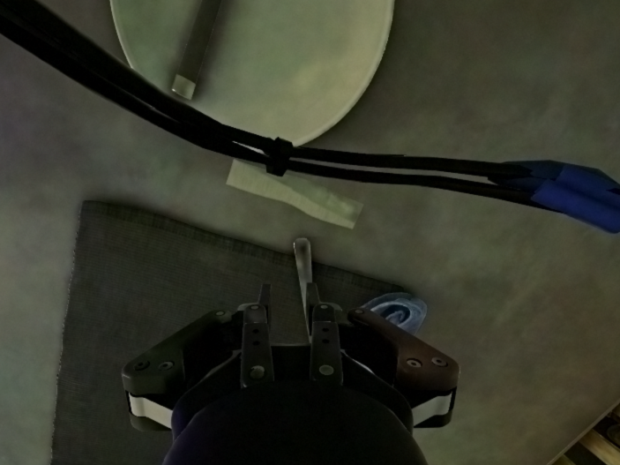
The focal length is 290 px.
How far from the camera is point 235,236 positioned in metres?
0.27

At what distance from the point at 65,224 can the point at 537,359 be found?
0.52 m

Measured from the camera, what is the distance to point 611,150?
11.28 inches

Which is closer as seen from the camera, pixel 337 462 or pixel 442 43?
pixel 337 462

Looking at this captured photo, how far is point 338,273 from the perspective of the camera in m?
0.29

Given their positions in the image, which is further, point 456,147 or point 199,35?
point 456,147

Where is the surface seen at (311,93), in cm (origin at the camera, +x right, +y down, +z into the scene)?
(-0.1, -10.9, 23.6)

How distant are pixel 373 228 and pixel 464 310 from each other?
0.452 ft

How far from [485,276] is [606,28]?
0.721 ft

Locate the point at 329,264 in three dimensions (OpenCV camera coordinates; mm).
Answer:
(16, 34, 289)

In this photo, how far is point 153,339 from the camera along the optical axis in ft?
0.94

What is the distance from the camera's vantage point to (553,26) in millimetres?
256

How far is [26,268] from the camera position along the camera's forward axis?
0.852 feet

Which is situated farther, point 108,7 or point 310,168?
point 108,7

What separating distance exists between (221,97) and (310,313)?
183 mm

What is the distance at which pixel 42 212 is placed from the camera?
9.79 inches

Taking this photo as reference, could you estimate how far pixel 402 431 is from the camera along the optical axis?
0.228 ft
